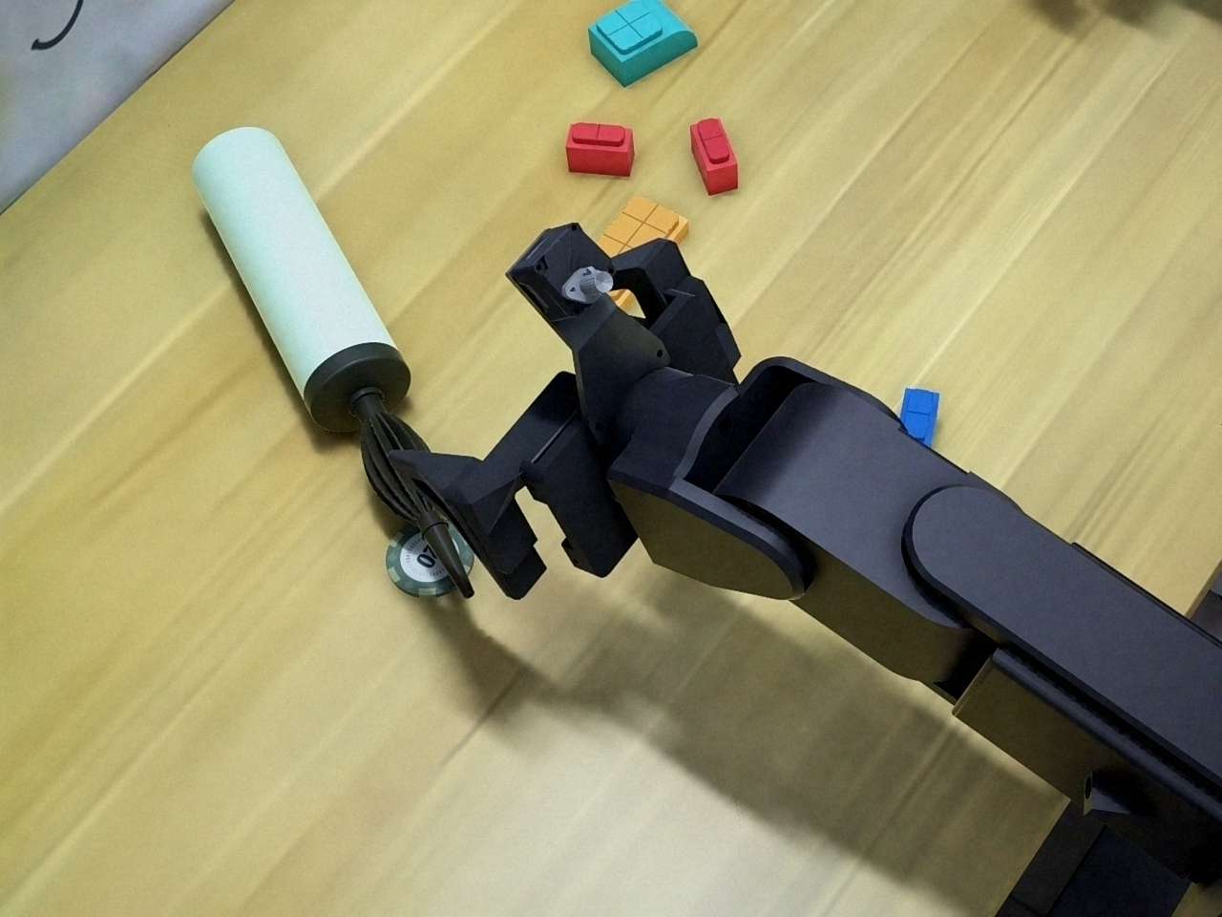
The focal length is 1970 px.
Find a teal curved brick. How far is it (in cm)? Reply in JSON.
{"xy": [637, 47], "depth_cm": 101.0}
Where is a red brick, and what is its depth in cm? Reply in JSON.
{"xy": [713, 174], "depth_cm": 96.8}
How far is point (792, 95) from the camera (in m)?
1.012
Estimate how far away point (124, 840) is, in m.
0.822
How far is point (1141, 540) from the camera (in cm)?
86.2
